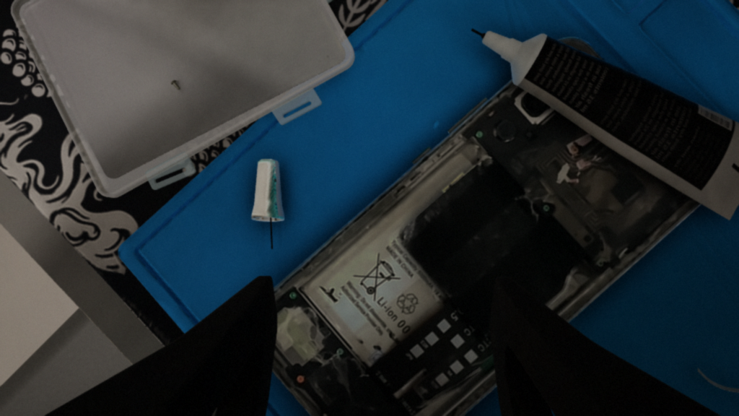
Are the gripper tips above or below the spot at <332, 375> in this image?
above
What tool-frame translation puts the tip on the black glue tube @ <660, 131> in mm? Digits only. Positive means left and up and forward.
[-90, 8, 74]
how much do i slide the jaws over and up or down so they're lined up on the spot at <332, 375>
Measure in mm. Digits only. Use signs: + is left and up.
[17, -72]
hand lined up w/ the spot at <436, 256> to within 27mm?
nope
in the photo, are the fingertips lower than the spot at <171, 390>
nope
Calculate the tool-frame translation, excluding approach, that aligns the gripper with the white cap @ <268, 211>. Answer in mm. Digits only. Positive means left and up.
[40, -22]
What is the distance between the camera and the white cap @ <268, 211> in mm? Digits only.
192
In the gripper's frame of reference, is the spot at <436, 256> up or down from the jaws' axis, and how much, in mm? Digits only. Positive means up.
-34
